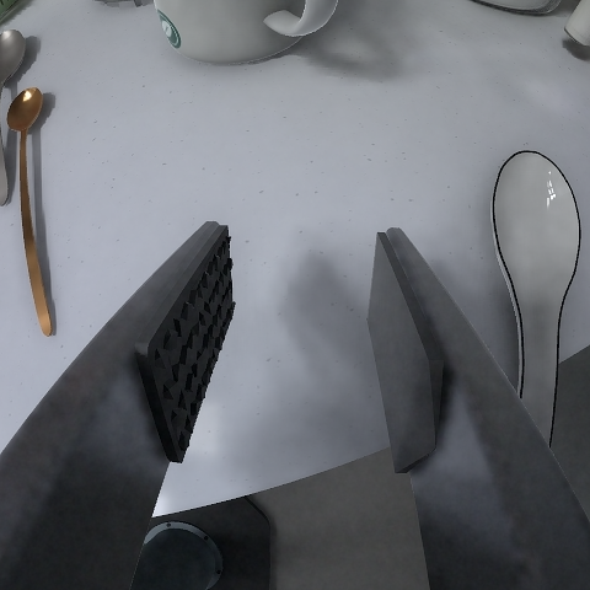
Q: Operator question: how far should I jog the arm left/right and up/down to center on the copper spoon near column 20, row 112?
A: 16.0 centimetres left and 5.8 centimetres up, roughly.
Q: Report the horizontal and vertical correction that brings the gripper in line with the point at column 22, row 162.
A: I'd say 13.6 centimetres left and 3.0 centimetres up.
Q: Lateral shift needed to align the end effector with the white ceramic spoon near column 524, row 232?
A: Something like 9.0 centimetres right.
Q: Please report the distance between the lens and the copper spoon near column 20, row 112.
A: Around 15.0 centimetres.
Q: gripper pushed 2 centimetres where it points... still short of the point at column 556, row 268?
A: Yes
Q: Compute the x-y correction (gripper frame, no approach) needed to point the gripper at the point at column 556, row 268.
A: You'd move 10.1 centimetres right and 1.3 centimetres down.
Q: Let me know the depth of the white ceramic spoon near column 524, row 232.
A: It's roughly 13.8 centimetres from the lens.
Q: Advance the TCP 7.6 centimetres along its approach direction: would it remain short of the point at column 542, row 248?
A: No
